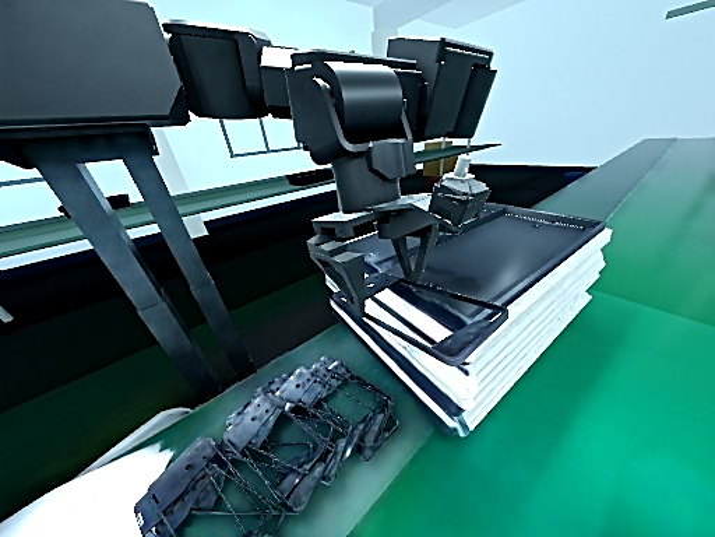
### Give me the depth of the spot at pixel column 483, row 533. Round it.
I'd estimate 11 in.

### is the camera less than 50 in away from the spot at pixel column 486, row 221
Yes

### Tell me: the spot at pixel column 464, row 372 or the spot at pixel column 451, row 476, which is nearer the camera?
The spot at pixel column 464, row 372 is closer.

